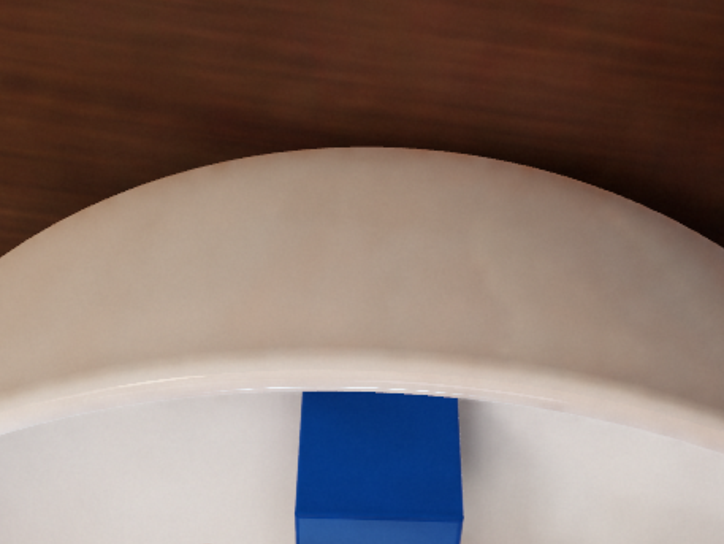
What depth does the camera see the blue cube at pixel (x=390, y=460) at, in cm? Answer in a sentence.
Relative to the camera, the blue cube at pixel (x=390, y=460) sits at a depth of 15.0 cm.
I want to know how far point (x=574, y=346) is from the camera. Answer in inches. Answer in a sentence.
Measured from the camera, point (x=574, y=346) is 3.7 in away.
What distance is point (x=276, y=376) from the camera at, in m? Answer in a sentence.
Measured from the camera, point (x=276, y=376) is 0.090 m away.
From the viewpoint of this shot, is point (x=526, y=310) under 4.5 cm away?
nope
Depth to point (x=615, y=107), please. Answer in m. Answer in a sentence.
The estimated depth of point (x=615, y=107) from the camera is 0.139 m.
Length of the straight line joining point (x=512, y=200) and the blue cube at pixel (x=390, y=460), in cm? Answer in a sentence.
The blue cube at pixel (x=390, y=460) lies at a distance from point (x=512, y=200) of about 4.8 cm.
